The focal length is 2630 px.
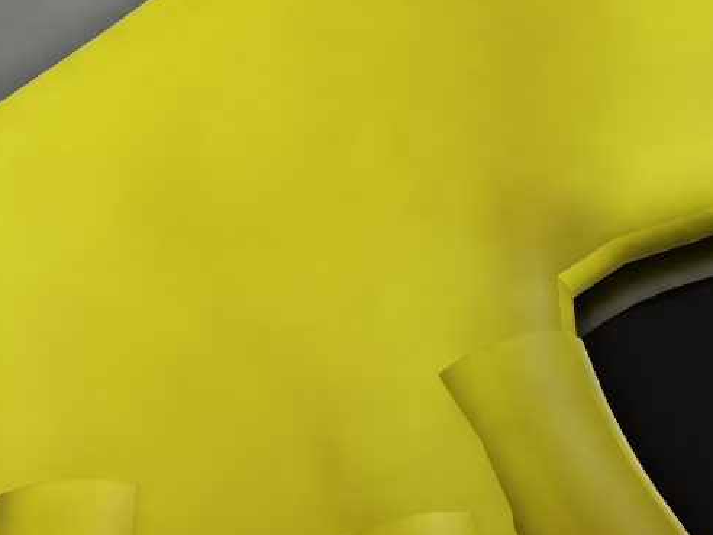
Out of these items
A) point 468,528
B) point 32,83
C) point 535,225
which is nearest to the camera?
point 468,528

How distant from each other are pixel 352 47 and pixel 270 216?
3.0cm

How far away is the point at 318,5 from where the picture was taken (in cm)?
37.9

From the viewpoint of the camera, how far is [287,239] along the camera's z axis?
1.173ft

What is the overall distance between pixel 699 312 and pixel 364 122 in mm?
53

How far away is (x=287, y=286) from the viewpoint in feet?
1.160

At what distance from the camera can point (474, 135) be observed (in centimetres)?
36.3

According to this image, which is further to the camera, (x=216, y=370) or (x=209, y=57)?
(x=209, y=57)

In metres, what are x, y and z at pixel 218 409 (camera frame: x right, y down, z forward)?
(-0.018, 0.019, 0.345)

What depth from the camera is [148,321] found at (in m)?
0.354

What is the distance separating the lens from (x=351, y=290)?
0.352 metres

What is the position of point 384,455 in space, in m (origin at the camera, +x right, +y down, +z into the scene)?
(0.004, 0.024, 0.338)

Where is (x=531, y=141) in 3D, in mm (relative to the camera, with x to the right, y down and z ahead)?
(24, -17, 361)

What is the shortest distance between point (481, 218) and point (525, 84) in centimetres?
2.3

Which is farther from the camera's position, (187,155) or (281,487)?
(187,155)

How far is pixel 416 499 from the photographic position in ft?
1.098

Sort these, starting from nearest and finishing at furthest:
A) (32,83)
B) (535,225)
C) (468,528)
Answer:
1. (468,528)
2. (535,225)
3. (32,83)

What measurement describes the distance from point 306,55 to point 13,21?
52 millimetres

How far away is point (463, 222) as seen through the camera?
1.167 ft

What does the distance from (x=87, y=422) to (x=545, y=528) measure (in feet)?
0.206

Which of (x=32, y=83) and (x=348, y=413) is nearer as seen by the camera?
(x=348, y=413)

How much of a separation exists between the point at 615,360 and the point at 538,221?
2.2 cm

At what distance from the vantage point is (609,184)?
356 mm
